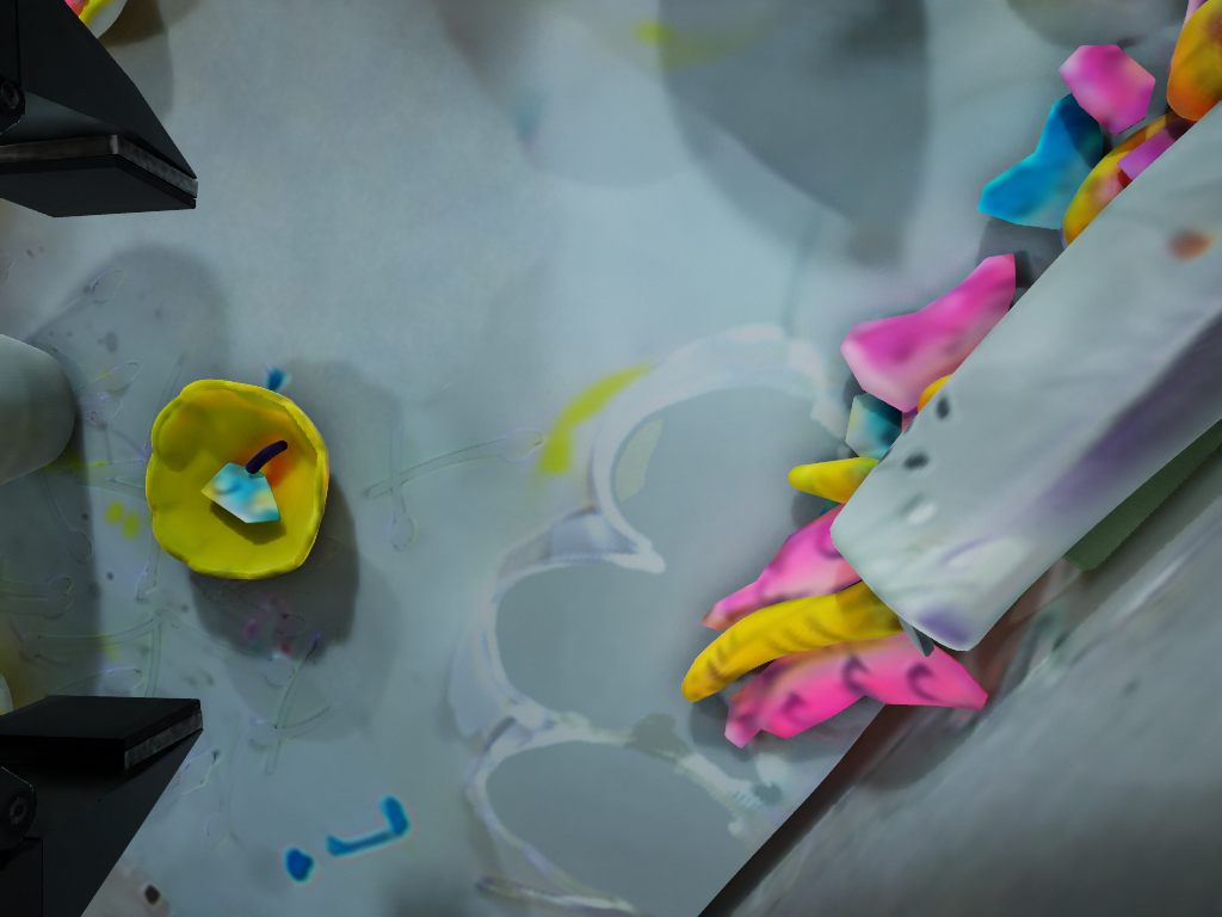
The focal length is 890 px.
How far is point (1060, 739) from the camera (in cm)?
17.0
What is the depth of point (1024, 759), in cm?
17.6
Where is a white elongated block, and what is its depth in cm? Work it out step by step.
Position in the image: (1147, 269)
Edges: (1007, 313), (1162, 467)
Size in the image = √((1162 - 1007)² + (467 - 313)²) = 218 px
True size ≈ 4.7 cm
Depth = focal length × true size / size in the image = 890 × 4.7 / 218 = 19.2 cm
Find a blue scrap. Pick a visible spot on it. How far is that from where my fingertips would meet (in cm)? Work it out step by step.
Where the fingertips would meet: at (165, 455), depth ≈ 16.4 cm
Blue scrap: at (244, 500), depth ≈ 26.5 cm
Ahead = object depth - fingertip depth = 26.5 - 16.4 = 10.1 cm
Right of the fingertips ≈ -2.7 cm
Down from the fingertips ≈ 1.3 cm
Straight-line distance = √(ahead² + right² + down²) = √(10.1² + (-2.7)² + 1.3²) = 10.5 cm
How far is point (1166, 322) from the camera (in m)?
0.17
